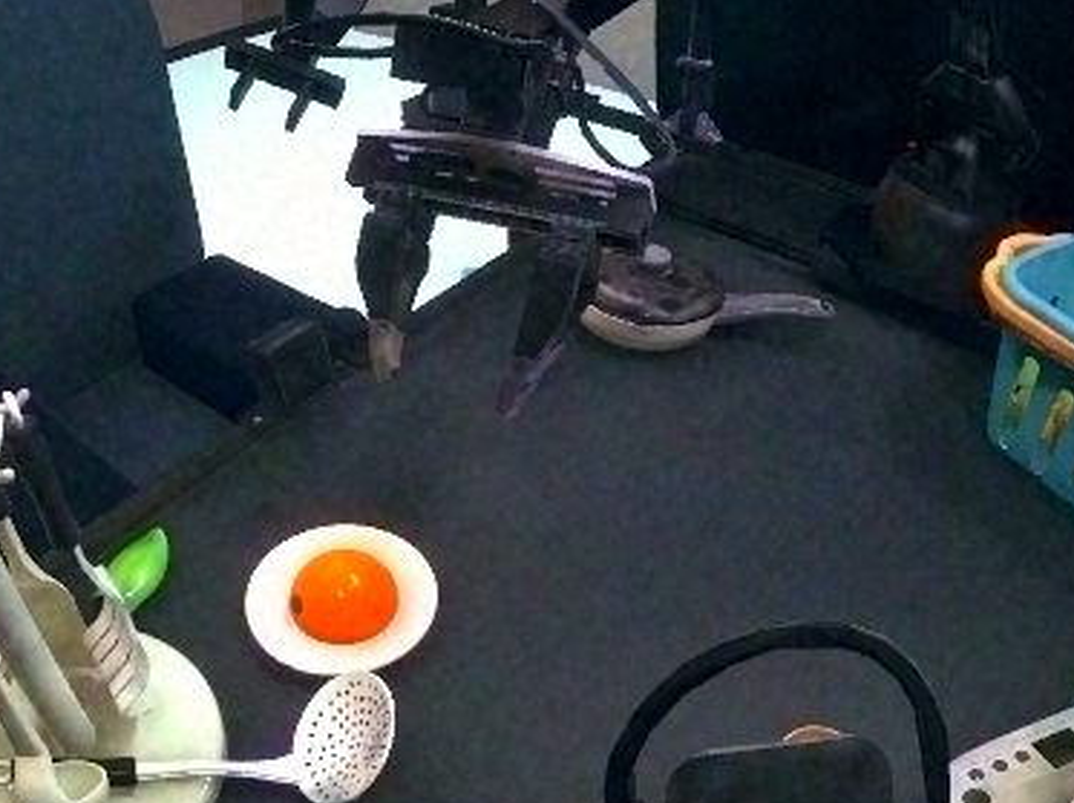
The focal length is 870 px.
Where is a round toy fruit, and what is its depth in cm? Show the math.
Location: (323, 588)
Edges: (288, 597), (399, 597)
Size in pixels = 399 - 288 = 111 px
Real size ≈ 5.6 cm
Distance = focal length · real size / size in pixels = 870 · 5.6 / 111 = 43.9 cm
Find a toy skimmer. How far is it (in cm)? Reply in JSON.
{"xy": [326, 726], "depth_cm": 36.9}
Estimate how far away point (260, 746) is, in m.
0.369
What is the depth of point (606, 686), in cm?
40.8
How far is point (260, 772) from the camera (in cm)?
34.7
